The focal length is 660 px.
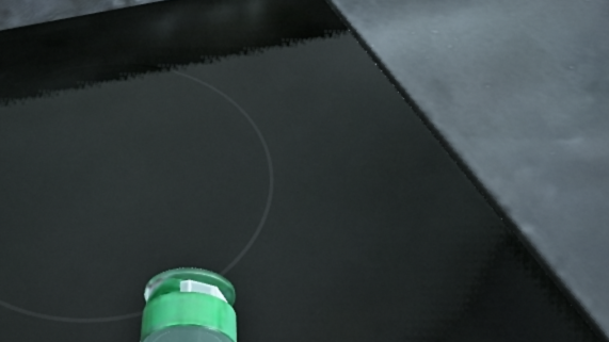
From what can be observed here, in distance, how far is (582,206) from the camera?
11.89 inches

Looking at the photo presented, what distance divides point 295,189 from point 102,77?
118 millimetres

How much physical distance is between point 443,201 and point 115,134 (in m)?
0.147

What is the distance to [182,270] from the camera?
0.681 ft

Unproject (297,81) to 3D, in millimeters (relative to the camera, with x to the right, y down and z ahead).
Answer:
(-5, -46, 341)

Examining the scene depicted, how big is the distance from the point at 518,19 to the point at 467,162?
12.1 cm

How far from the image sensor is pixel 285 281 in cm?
26.0

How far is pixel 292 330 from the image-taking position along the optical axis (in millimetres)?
246

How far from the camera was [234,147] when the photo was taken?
30.5cm

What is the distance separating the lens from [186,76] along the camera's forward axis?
1.099ft

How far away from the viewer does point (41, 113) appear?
0.305 meters

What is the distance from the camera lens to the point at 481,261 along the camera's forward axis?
27.9 cm

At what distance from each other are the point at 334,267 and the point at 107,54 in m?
0.168

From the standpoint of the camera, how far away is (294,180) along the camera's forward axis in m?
0.296

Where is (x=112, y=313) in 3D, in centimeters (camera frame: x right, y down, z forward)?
(-7.1, 5.3, 24.0)

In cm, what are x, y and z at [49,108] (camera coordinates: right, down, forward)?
(-12.4, -3.1, 30.8)

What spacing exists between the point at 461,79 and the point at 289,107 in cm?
8.8

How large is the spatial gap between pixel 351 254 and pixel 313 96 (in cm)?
9.4
